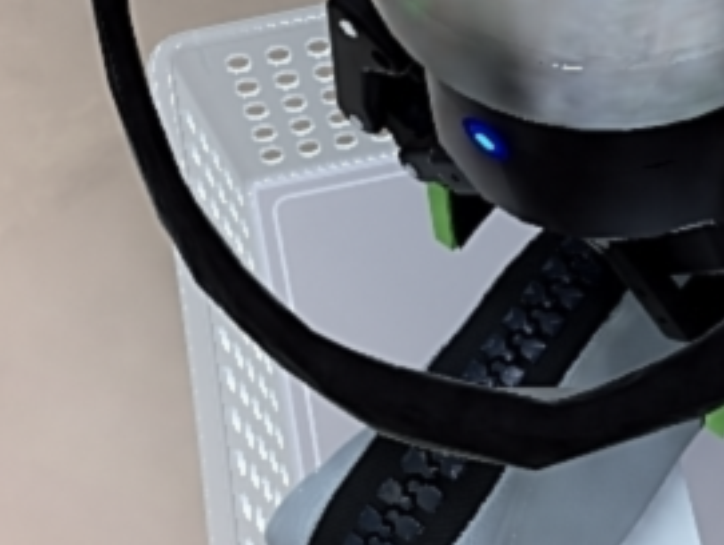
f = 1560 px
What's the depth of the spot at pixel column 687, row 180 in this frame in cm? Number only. 28.4
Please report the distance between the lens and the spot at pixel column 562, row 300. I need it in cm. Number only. 38.2
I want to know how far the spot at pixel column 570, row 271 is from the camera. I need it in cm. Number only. 38.8
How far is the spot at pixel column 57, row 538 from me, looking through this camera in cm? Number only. 47.7
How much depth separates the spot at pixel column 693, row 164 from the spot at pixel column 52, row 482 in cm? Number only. 20.6
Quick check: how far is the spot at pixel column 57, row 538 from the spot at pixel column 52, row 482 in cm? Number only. 1.8
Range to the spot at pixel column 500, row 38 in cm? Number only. 23.6
